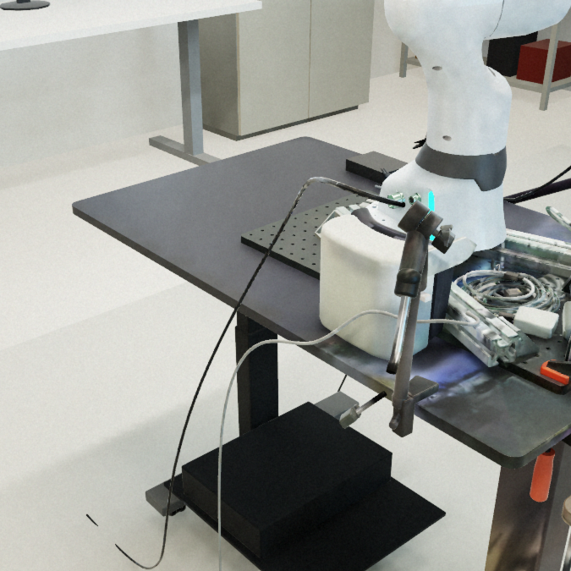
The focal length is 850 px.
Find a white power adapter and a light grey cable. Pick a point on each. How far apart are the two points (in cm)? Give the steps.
White power adapter: pixel (536, 327), depth ≈ 109.6 cm
Light grey cable: pixel (390, 314), depth ≈ 101.1 cm
Gap in the image plane ≈ 20.5 cm
Depth gap = 109.6 - 101.1 = 8.5 cm
Straight-line distance = √(gap in the image plane² + depth gap²) = √(20.5² + 8.5²) = 22.2 cm
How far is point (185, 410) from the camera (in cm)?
221.1
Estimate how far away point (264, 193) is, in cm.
161.0
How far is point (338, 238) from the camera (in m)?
1.075
